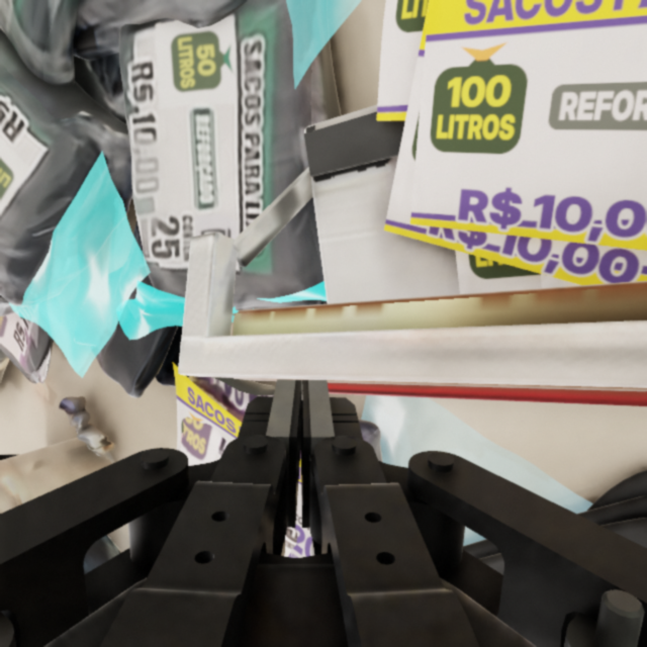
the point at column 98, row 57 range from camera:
36.9 cm
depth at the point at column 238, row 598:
6.5 cm
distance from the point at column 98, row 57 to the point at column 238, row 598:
39.1 cm
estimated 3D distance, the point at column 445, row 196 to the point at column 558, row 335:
9.6 cm
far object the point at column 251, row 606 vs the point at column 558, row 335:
the point at column 558, row 335
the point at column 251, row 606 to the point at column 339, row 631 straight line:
1.2 cm
